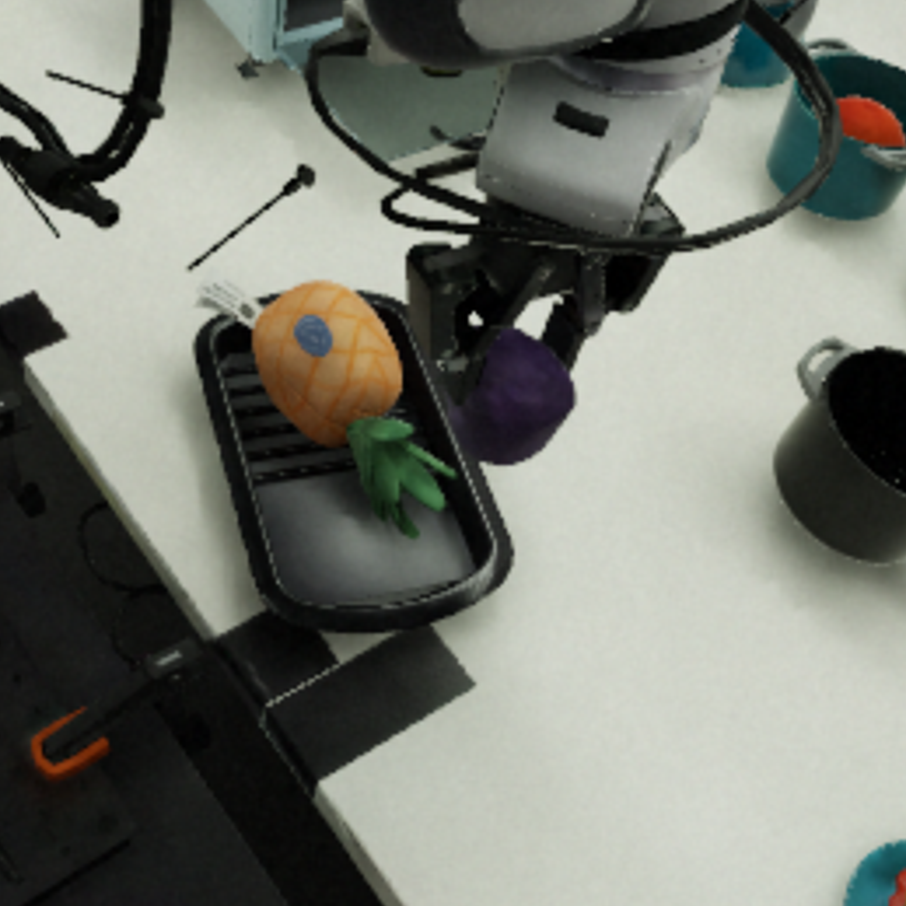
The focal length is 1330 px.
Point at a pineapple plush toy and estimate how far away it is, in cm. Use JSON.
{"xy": [306, 362], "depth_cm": 79.8}
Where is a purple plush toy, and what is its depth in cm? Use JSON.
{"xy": [501, 414], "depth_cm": 66.0}
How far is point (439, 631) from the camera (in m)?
0.76
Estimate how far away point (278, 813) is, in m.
1.46
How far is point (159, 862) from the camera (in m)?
0.70
